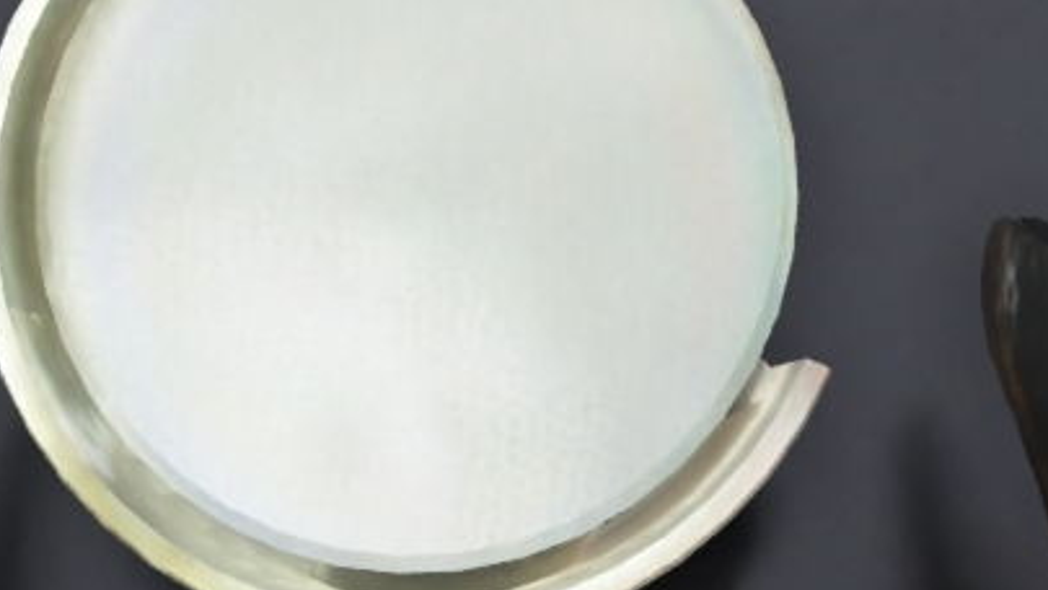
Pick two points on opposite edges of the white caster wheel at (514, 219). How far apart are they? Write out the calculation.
Actual span ≈ 4.5 cm
Edge pixels: (20, 411), (788, 114)
Span in the image = √((788 − 20)² + (411 − 114)²) = 823 px
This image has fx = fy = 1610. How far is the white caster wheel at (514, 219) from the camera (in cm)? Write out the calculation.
Distance from the camera = focal length × actual span / span in the image = 1610 × 4.5 / 823 = 8.8 cm
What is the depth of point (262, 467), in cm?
8.6
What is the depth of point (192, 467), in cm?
8.6
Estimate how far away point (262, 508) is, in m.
0.086
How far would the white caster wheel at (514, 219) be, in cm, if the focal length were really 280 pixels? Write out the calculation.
Distance from the camera = focal length × actual span / span in the image = 280 × 4.5 / 823 = 1.5 cm
